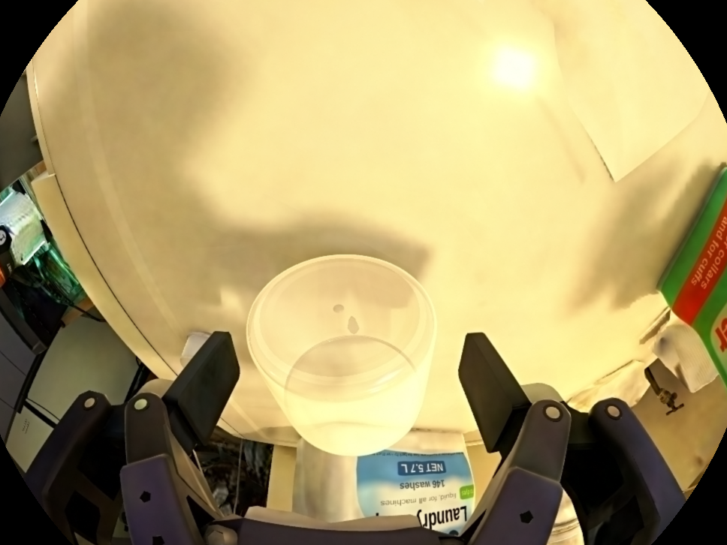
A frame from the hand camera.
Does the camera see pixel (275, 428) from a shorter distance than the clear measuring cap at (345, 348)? no
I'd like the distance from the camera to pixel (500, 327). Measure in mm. approximately 144 mm
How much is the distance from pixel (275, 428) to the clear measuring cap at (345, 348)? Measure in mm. approximately 315 mm
